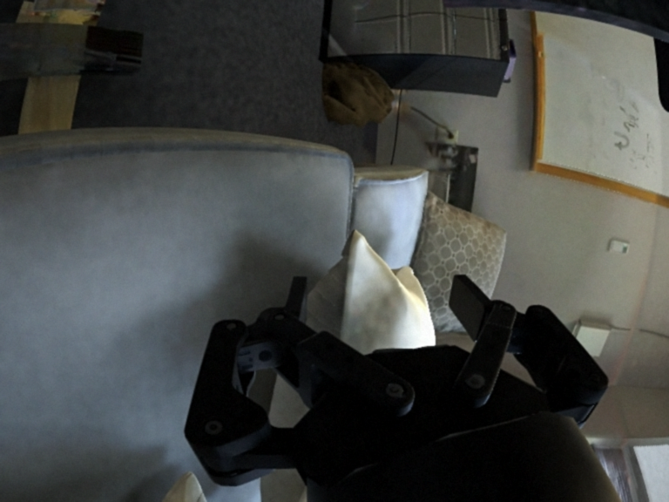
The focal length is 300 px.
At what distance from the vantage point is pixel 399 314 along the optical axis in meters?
0.162

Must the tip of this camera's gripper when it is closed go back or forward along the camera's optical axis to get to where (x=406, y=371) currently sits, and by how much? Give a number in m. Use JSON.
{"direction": "back", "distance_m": 0.085}

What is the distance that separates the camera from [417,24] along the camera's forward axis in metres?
0.793

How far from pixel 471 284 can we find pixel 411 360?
73mm

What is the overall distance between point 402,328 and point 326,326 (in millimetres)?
44

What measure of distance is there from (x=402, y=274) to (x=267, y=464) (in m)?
0.424

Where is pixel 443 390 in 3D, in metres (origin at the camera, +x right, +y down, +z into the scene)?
(0.034, 0.043, 0.081)

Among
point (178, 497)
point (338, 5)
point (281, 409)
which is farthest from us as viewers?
point (338, 5)

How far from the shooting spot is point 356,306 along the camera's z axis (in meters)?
0.146

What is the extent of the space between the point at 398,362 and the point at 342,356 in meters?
0.021

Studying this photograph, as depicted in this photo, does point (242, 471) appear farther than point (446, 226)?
No

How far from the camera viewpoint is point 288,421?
172mm

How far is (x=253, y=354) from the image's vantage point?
11.0cm

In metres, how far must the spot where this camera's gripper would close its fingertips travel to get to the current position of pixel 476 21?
1.055

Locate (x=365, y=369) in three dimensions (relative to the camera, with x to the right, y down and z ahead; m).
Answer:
(0.009, 0.034, 0.081)

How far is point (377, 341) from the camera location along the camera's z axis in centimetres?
15.0

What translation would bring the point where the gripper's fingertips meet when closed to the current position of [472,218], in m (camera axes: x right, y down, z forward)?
(0.478, -0.137, 0.831)

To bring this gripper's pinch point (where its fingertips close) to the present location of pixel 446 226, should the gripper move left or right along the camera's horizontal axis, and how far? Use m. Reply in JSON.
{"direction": "right", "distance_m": 0.347}

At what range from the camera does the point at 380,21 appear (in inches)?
32.98

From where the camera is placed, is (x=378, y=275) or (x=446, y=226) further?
(x=446, y=226)

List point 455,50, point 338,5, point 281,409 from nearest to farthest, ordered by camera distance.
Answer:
point 281,409 < point 455,50 < point 338,5

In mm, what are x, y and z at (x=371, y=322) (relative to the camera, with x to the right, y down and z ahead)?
(19, 36, 149)

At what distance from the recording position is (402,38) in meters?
0.839

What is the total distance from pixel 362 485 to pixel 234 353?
65mm

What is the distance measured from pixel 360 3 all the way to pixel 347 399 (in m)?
1.234

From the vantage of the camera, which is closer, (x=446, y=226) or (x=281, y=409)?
(x=281, y=409)

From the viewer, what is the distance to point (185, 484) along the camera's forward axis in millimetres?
116
